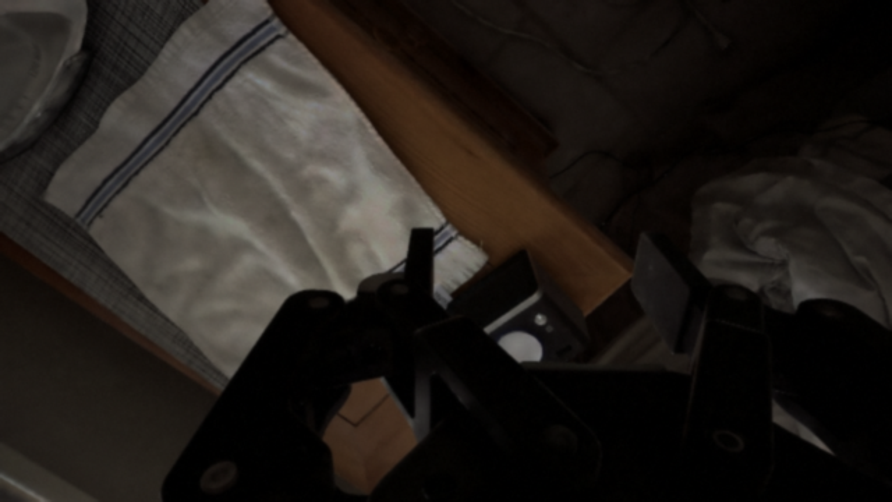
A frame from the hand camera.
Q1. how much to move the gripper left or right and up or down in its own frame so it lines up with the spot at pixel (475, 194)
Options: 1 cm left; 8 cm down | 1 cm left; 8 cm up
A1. 1 cm left; 8 cm down

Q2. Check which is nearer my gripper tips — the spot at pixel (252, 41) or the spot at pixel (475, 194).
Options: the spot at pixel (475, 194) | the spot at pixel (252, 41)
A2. the spot at pixel (475, 194)

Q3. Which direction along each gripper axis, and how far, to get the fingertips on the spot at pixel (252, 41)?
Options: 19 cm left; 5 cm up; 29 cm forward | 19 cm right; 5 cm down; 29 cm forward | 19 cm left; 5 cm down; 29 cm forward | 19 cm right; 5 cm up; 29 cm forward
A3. 19 cm left; 5 cm up; 29 cm forward

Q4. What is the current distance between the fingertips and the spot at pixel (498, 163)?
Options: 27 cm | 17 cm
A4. 27 cm

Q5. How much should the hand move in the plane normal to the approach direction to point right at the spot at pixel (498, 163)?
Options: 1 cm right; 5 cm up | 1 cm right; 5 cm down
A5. 1 cm right; 5 cm down

